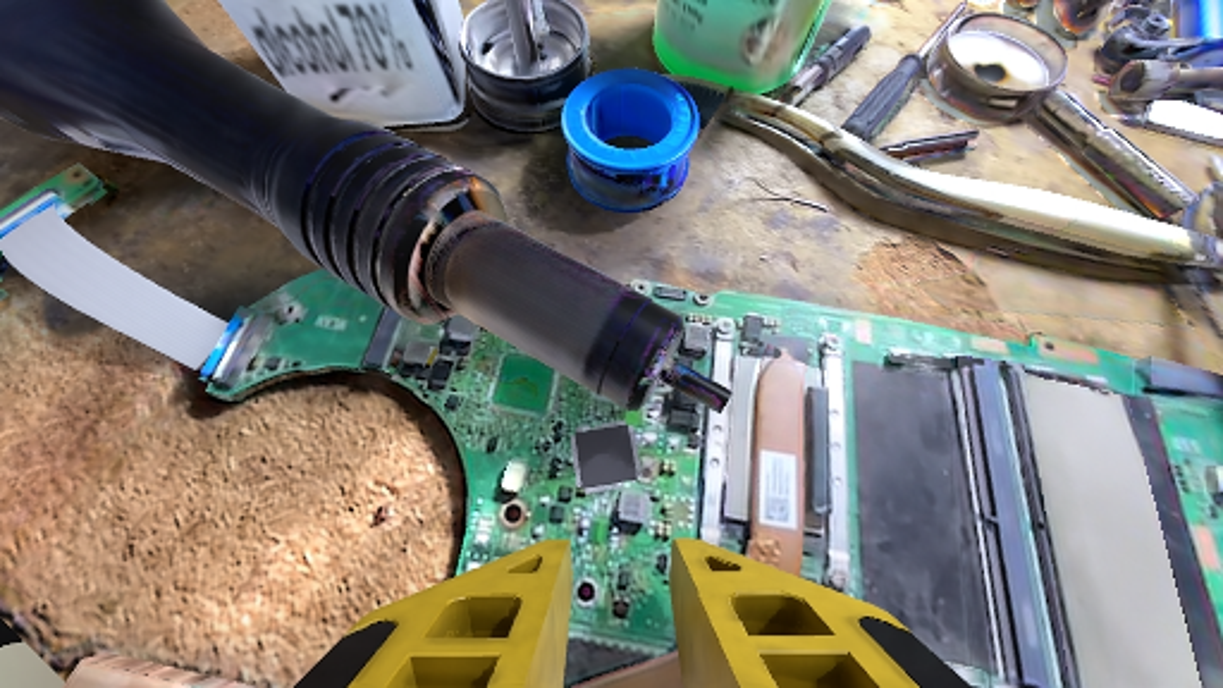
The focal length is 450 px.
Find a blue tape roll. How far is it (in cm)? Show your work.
Position in the image: (636, 111)
Edges: (630, 69), (630, 212)
Span in pixels = 212 − 69 = 143 px
Real span ≈ 4.3 cm
Depth = focal length × real span / span in pixels = 450 × 4.3 / 143 = 13.5 cm
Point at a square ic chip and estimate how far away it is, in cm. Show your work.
Position in the image: (612, 464)
Edges: (573, 463), (637, 451)
Span in pixels = √((637 − 573)² + (463 − 451)²) = 65 px
Real span ≈ 1.5 cm
Depth = focal length × real span / span in pixels = 450 × 1.5 / 65 = 10.4 cm
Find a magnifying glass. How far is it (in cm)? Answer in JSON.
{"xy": [999, 60], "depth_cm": 15.7}
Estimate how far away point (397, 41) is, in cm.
12.4
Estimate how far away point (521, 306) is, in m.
0.090
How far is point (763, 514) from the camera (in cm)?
9.9
